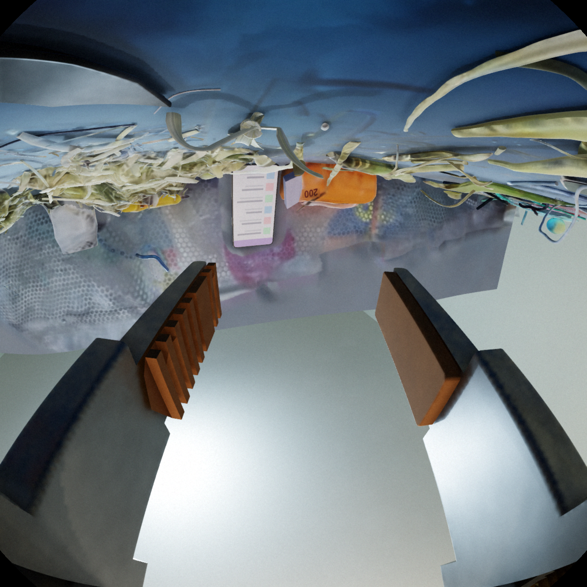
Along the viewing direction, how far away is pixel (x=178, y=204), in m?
Approx. 0.444 m
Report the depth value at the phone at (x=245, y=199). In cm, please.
Approx. 43.5 cm
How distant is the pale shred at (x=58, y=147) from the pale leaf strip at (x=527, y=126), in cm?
Approx. 23.8 cm
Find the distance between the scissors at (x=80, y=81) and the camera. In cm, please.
Approx. 4.4 cm
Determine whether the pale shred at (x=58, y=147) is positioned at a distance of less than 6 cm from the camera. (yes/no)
No
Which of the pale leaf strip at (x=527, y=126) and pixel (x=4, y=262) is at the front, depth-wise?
The pale leaf strip at (x=527, y=126)
